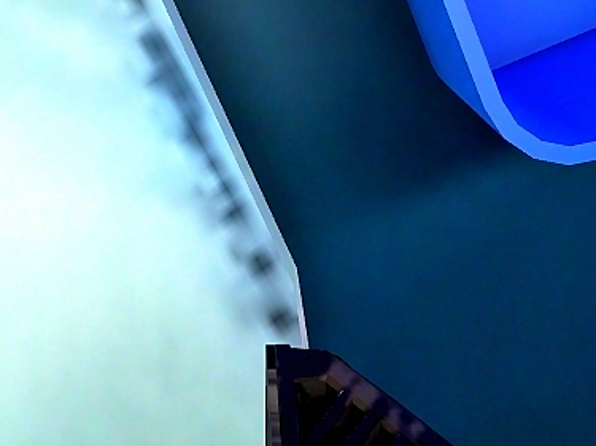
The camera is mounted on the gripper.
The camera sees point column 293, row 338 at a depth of 19.7 centimeters.
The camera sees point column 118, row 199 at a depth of 18.5 centimeters.
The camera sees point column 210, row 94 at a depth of 19.6 centimeters.
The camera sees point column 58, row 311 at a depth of 18.8 centimeters.
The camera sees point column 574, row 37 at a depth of 21.5 centimeters.
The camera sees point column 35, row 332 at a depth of 18.8 centimeters.
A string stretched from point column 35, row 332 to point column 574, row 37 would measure 10.5 centimeters.
